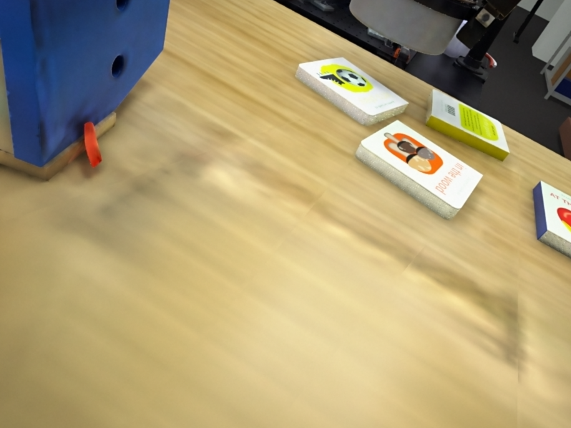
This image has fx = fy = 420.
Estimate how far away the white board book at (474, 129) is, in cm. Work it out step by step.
Actual size ≈ 10.5 cm
Opposite edges: (426, 105), (507, 146)
Apparent size = √((507 − 426)² + (146 − 105)²) = 91 px
Depth = focal length × actual size ÷ apparent size = 420 × 10.5 ÷ 91 = 48.5 cm
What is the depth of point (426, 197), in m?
0.340
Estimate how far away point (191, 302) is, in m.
0.201
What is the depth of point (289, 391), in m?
0.186
